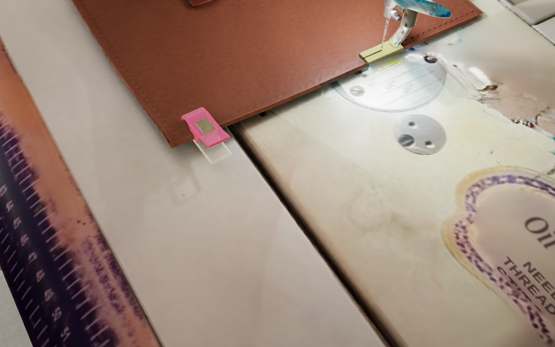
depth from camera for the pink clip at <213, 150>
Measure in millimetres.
About 280 mm.
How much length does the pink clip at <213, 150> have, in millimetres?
I'd put the pink clip at <213, 150> at 27 mm.
